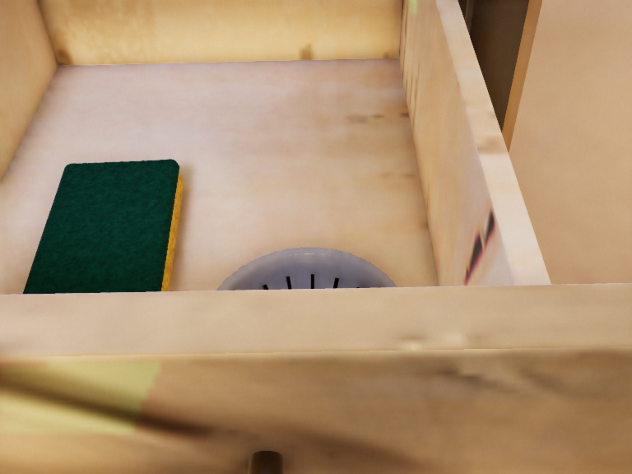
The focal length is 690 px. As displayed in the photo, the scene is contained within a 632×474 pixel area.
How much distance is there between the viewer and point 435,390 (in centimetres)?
14.9

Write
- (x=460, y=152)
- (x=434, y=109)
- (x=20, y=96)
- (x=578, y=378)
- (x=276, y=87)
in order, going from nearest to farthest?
(x=578, y=378), (x=460, y=152), (x=434, y=109), (x=20, y=96), (x=276, y=87)

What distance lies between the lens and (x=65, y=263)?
28.9cm

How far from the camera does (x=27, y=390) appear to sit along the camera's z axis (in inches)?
5.81

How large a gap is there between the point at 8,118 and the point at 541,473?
31.9 cm

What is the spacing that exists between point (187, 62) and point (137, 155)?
9.5cm

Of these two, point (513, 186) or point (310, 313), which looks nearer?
point (310, 313)

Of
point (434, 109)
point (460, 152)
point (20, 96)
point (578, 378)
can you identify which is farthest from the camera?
point (20, 96)

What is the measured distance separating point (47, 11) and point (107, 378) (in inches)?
13.27

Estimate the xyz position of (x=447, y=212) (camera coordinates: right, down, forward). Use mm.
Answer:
(53, -10, 278)

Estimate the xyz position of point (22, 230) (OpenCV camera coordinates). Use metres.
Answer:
(-0.142, -0.003, 0.332)

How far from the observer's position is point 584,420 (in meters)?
0.158

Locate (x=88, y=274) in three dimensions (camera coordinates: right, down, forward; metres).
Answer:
(-0.094, 0.015, 0.284)

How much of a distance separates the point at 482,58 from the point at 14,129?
0.293m

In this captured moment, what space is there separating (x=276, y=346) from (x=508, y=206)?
3.75 inches

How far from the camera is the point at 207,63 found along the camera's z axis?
1.434 feet

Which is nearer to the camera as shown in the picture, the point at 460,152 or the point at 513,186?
the point at 513,186

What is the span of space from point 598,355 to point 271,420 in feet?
0.237

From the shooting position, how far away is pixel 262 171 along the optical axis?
14.14 inches

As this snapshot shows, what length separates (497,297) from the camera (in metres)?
0.148

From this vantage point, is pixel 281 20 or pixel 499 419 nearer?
pixel 499 419

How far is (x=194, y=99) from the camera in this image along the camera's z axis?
1.339ft

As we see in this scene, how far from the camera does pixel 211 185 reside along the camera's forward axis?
1.155ft
